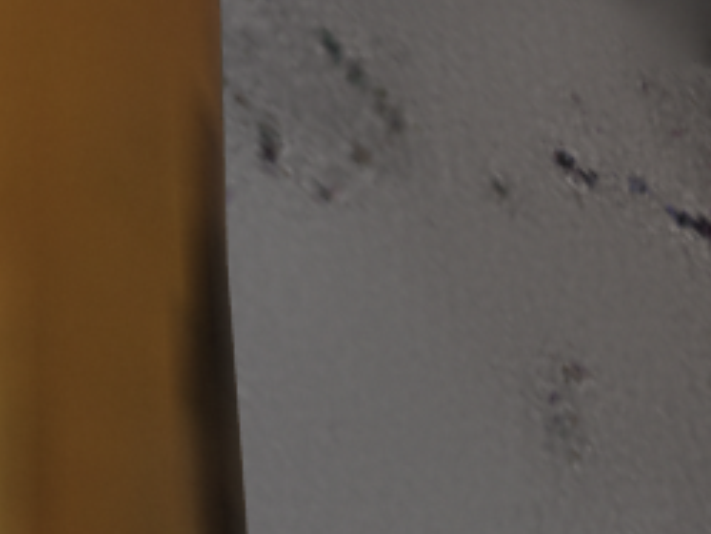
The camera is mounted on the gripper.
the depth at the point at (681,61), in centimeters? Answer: 40.8cm.
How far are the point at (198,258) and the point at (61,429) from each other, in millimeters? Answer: 15mm.
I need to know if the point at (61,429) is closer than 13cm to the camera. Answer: Yes.
